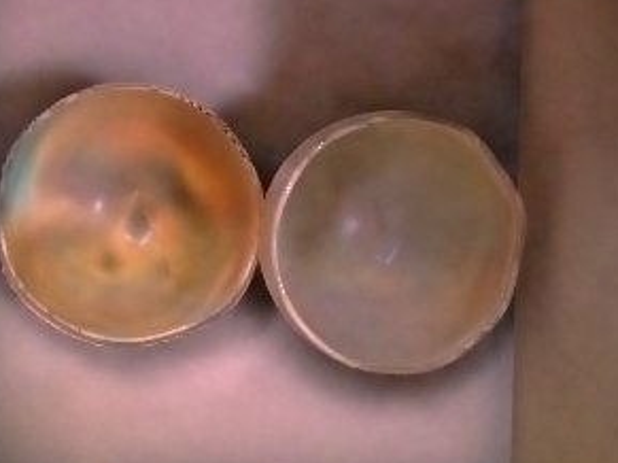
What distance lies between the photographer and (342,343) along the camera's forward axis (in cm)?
20.6

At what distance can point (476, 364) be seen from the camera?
0.222 m

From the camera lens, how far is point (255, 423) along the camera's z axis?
0.219 meters

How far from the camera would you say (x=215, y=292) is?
0.677 feet

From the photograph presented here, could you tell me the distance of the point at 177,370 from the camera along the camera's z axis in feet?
0.717

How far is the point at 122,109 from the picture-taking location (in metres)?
0.207

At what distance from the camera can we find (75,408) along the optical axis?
0.217 m
